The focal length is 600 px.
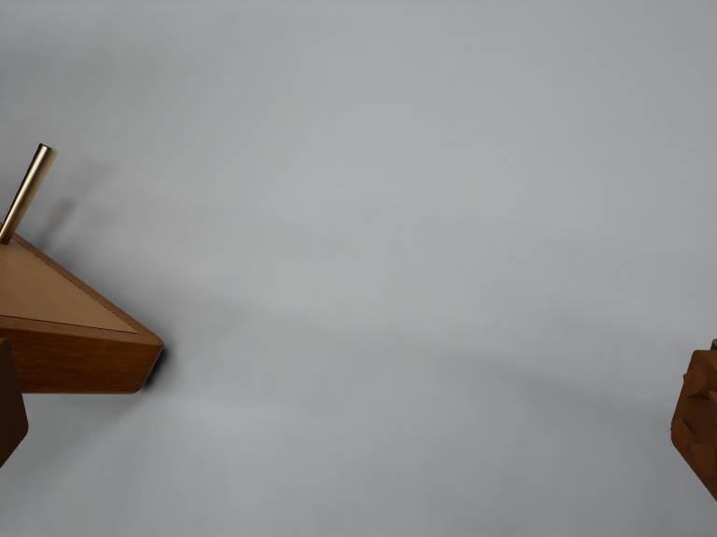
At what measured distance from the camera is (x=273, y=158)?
0.24m

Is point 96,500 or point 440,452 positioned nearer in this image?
point 440,452

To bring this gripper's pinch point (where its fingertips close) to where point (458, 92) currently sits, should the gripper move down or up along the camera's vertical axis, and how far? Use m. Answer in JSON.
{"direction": "up", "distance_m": 0.077}

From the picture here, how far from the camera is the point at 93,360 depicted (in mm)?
191

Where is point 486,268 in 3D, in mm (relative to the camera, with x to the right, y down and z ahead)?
(41, 0, 194)

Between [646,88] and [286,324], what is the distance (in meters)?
0.14

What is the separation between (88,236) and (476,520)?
192 millimetres

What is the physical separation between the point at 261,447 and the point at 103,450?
0.07m

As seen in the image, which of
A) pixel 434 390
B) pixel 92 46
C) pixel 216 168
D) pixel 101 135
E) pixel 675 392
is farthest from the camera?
pixel 92 46

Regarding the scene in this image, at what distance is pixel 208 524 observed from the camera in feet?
0.64

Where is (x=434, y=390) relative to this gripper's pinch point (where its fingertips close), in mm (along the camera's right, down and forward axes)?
(24, 24, 120)

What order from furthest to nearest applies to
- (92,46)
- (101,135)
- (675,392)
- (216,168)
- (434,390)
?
(92,46)
(101,135)
(216,168)
(434,390)
(675,392)

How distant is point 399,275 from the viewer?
20.3cm

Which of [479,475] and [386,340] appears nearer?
[479,475]

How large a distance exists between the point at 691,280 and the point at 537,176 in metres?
0.06

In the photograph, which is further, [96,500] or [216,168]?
[216,168]

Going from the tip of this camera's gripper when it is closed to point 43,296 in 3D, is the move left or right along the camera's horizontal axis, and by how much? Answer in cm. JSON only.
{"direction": "left", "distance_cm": 10.5}

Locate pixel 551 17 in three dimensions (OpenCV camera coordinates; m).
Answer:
(0.069, -0.090, 0.217)

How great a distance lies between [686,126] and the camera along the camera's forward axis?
0.19 metres

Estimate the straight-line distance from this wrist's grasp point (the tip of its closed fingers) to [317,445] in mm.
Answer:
134

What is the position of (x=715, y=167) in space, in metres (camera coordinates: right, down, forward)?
(0.107, -0.030, 0.180)

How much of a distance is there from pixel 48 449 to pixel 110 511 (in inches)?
1.53

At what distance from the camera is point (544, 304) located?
7.24 inches

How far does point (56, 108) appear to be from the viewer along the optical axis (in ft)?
0.96

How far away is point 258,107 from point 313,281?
8.4 centimetres

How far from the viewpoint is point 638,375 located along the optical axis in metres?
0.17

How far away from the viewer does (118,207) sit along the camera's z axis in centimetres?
25.7
